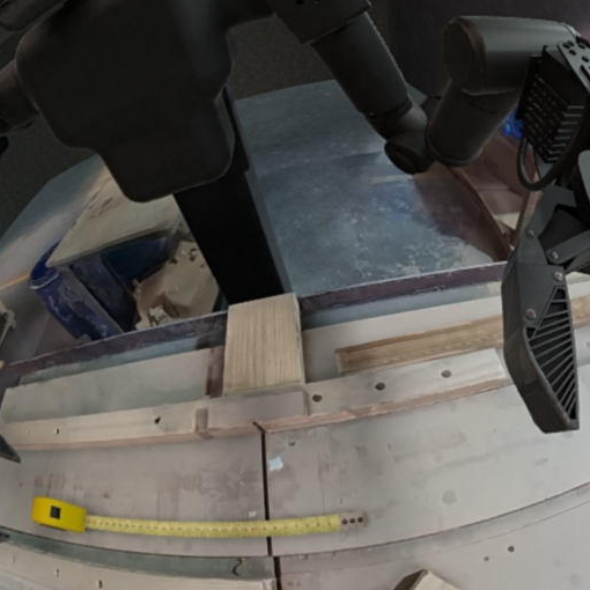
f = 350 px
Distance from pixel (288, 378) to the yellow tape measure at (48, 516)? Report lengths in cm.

The real-world distance between the yellow tape measure at (48, 516) and pixel (288, 378) is approximately 32.1 cm.

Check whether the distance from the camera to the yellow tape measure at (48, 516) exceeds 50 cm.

nope

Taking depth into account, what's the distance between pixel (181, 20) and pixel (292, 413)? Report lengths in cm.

A string stretched from pixel (181, 20) to pixel (292, 413) would measure 42.1 cm.

